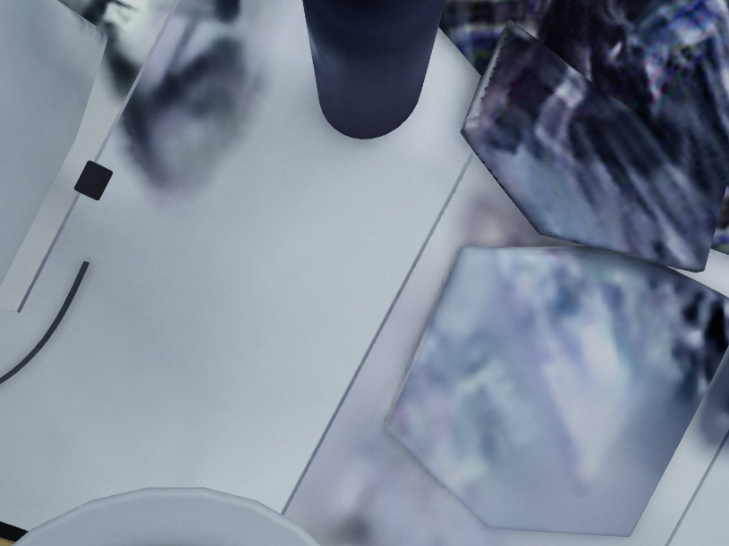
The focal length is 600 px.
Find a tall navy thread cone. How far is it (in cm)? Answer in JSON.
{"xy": [383, 28], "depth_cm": 25.0}
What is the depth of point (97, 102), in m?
0.423
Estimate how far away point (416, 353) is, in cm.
48.5
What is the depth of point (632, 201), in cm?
44.1
